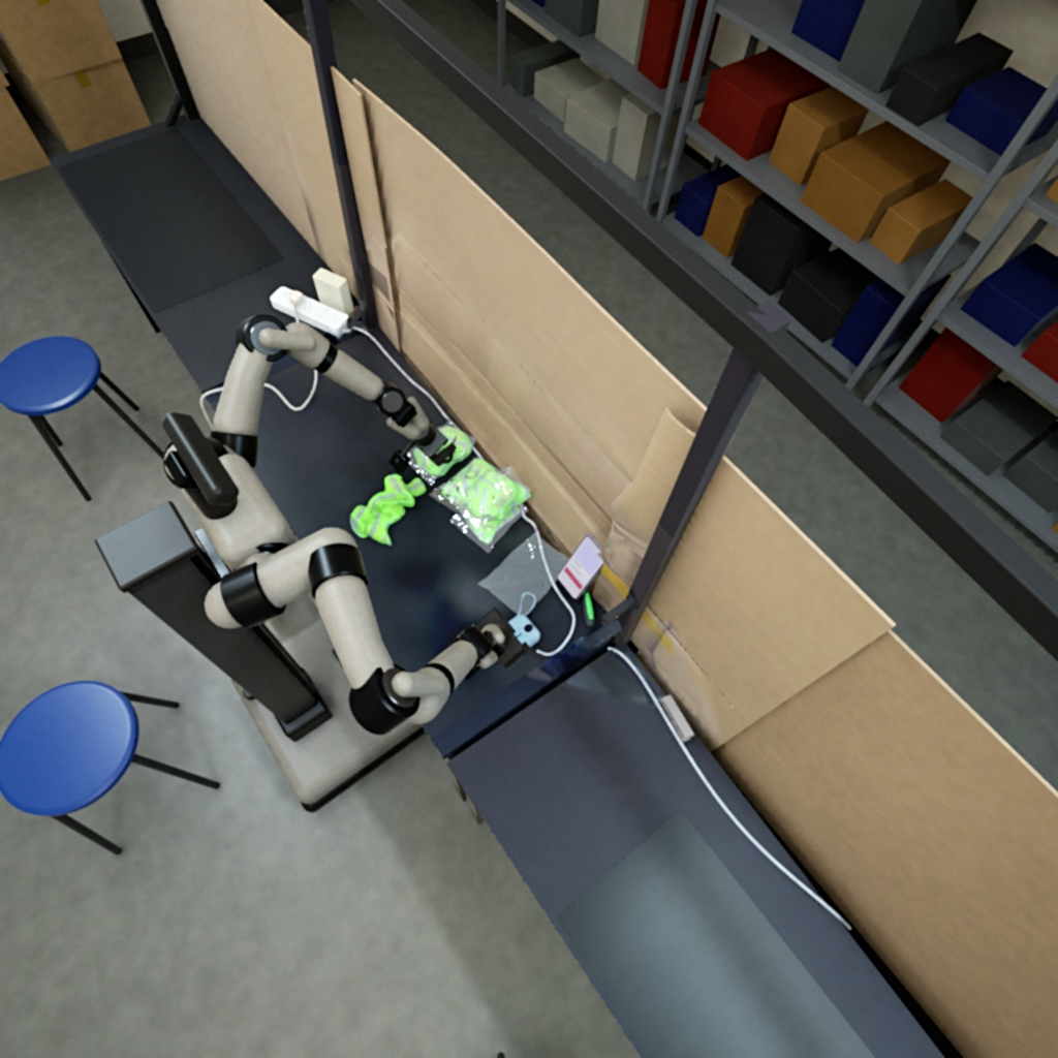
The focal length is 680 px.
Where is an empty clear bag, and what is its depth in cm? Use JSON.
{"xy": [519, 572], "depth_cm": 160.2}
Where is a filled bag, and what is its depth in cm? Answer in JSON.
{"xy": [481, 504], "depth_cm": 158.8}
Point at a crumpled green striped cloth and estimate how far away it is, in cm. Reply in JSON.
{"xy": [386, 511], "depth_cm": 165.3}
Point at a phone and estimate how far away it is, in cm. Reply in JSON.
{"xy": [580, 565], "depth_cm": 153.9}
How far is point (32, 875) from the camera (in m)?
1.921
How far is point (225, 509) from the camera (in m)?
1.093
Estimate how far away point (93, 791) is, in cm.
160.9
